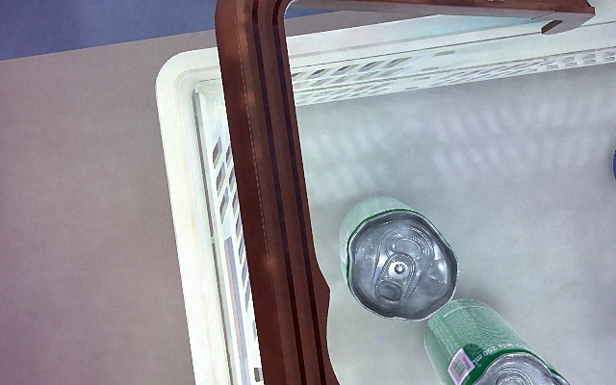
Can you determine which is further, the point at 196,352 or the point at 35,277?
the point at 35,277

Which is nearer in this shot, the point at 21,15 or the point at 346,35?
the point at 346,35

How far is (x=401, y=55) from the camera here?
0.266 metres

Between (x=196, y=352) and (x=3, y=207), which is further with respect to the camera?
(x=3, y=207)

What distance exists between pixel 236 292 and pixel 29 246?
21.8cm

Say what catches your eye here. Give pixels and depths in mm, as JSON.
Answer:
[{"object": "green drink can", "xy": [394, 263], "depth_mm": 298}]

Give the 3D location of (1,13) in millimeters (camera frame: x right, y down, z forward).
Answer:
(-616, -359, 1331)

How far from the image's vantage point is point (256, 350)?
1.084ft

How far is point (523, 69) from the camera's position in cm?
39.2

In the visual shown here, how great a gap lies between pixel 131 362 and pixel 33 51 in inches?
41.74

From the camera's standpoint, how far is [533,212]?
0.427 m

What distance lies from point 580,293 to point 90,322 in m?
0.326

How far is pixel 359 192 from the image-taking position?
1.416 feet

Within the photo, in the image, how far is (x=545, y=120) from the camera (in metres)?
0.425

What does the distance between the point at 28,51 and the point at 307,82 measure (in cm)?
118.9

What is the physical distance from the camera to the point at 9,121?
446 mm

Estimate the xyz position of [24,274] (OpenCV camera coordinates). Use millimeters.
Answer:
(-193, 56, 450)

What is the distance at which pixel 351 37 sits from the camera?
0.238m
